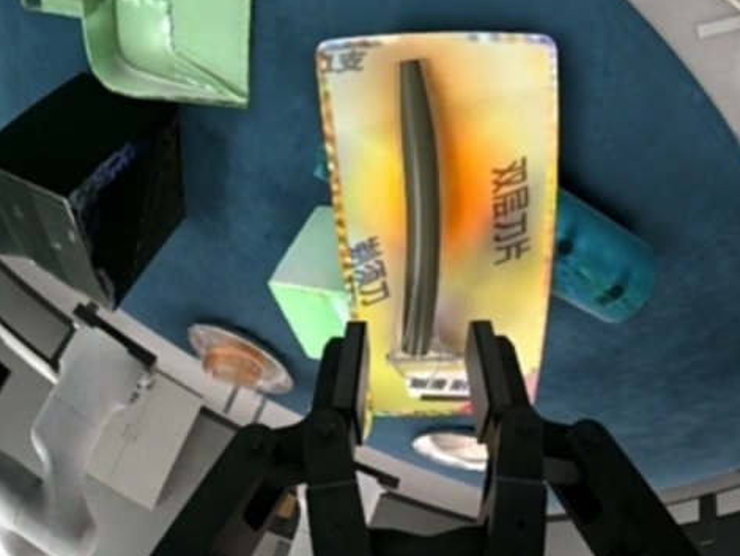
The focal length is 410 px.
Q: What's the camera depth reading for the black box at (65, 207) in inches? No need to be exact.
A: 6
Q: Range to the surface at (688, 107) in inches? No need to be exact.
A: 5
Q: Which is the far one, the teal cylinder at (613, 290) or the wrapped pastry at (214, 367)?
A: wrapped pastry
Q: What's the depth to the surface at (362, 230) in inches? No need to be exact.
A: 7
Q: Distance of the wrapped pastry at (214, 367) relative to the teal cylinder at (613, 290) in inches? No need to be exact.
A: 15
Q: Of the two, the surface at (317, 7) and the surface at (7, 38), which one is farther back?
A: surface at (7, 38)
Q: The light green dustpan at (191, 18): more than 3 in from the lens or not?
A: Yes.
Q: the depth at the surface at (236, 298) in inches? No need to be exact.
A: 15
